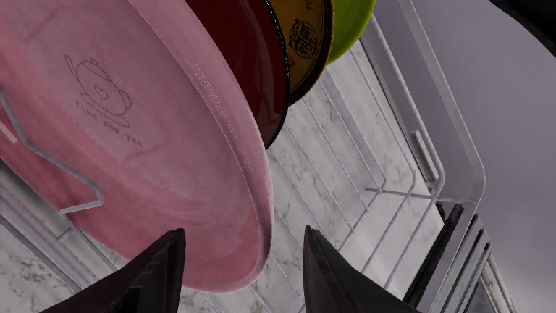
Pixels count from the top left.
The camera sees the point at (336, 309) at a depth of 3.4 inches.
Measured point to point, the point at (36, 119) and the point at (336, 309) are 8.5 inches apart.
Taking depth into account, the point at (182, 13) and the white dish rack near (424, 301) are 12.0 inches apart.
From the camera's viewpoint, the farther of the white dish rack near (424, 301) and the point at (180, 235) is the white dish rack near (424, 301).
